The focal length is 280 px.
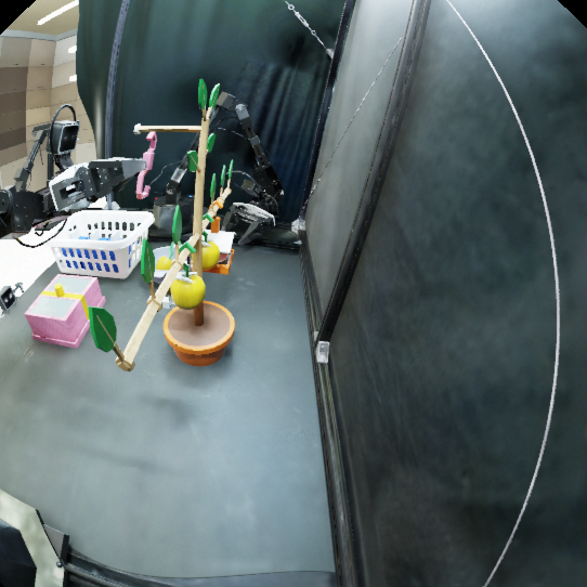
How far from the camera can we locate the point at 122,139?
2.484ft

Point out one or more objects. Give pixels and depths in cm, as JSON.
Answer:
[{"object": "white basket", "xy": [121, 247], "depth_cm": 51.9}, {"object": "yellow apple", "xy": [185, 301], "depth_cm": 33.2}, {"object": "tree", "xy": [103, 339], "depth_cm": 13.9}, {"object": "pink box lid", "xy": [62, 314], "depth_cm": 38.0}]

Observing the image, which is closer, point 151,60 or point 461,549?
point 461,549

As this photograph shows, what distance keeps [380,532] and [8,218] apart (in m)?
0.587

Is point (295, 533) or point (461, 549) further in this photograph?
point (295, 533)

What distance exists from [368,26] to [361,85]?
18.6 cm

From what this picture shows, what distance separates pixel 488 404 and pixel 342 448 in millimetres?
284

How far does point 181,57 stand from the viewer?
62.8cm

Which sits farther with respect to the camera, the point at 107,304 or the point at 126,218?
the point at 126,218

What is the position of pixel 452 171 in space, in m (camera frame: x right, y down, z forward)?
(0.134, -0.106, 0.195)

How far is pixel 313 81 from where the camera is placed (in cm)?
71.0

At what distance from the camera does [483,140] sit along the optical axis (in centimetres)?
15.3

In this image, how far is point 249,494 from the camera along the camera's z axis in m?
0.289

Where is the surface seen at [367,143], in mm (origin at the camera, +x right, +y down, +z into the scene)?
(122, -251, 407)

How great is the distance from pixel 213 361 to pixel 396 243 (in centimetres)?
34.3

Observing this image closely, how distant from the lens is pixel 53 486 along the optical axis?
0.207m

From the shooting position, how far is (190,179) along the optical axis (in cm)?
92.1

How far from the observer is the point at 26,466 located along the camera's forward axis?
0.683 feet
